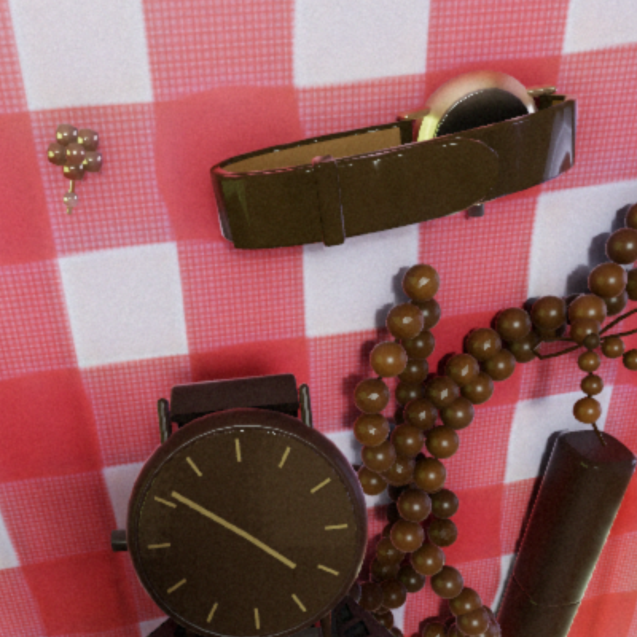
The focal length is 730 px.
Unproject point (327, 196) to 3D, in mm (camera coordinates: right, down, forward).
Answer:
(1, -21, 131)

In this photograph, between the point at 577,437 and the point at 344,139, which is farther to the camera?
the point at 577,437

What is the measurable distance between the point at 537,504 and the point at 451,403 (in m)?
0.05

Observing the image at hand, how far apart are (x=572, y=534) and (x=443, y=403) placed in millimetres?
56

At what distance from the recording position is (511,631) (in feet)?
0.68

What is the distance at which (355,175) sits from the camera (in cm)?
13.1

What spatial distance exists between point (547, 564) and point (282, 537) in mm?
116

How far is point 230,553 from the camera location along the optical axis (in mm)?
106

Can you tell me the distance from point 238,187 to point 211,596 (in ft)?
0.23

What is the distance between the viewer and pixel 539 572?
196mm

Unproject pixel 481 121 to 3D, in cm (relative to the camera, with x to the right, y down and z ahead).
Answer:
(3.2, -3.8, 15.2)

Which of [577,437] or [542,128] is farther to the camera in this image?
[577,437]

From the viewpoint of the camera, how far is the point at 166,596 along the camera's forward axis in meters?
0.10

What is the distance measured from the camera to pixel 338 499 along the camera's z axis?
10.7 centimetres

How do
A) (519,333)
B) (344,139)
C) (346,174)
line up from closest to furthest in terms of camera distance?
(346,174), (344,139), (519,333)

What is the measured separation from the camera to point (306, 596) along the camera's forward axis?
0.11 m

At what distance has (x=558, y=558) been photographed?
7.54 inches

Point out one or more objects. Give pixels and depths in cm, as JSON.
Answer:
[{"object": "long dark block", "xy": [526, 626], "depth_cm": 20.3}, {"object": "brown bead necklace", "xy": [390, 462], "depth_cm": 16.4}, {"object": "small brown earring", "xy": [82, 150], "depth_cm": 13.9}, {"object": "dark brown looped band", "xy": [343, 198], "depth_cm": 13.2}]
